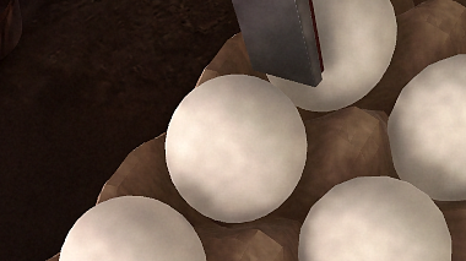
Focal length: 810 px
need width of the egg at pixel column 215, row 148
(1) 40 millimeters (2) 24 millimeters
1
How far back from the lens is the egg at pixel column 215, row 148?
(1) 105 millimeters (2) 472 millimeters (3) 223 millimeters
3
